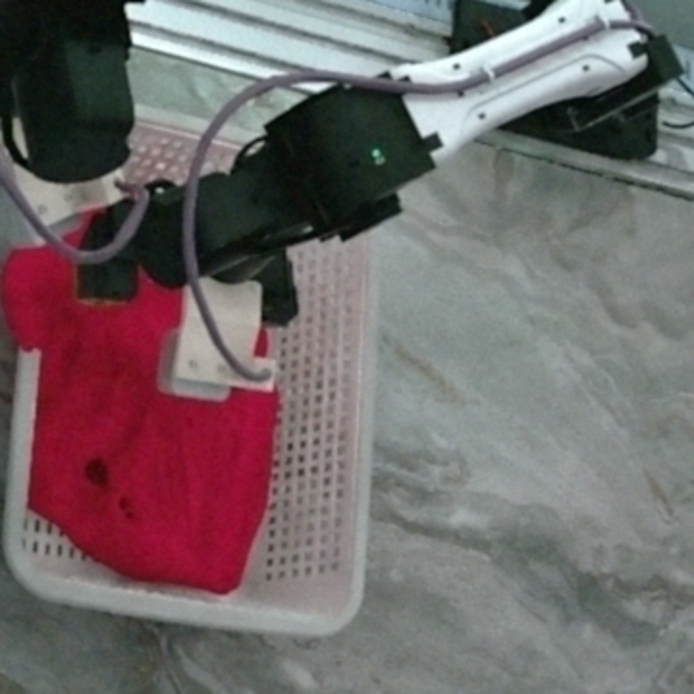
What's the z-distance of the white plastic basket at pixel (303, 615) from the camera?
Answer: approx. 1.60 m
Depth reading at the spot at (135, 14)?
Answer: approx. 1.75 m
the depth at the spot at (556, 220)?
Answer: approx. 1.90 m
What depth would a depth sensor at the camera report for the spot at (467, 490)?
Answer: approx. 1.80 m
Report the point-to-point distance between the spot at (322, 60) and the white plastic basket at pixel (303, 615).
Answer: approx. 0.47 m
How far from the spot at (193, 274) is the spot at (556, 220)?
Answer: approx. 0.63 m
how far is it the spot at (467, 490) to the spot at (531, 320)
Answer: approx. 0.16 m
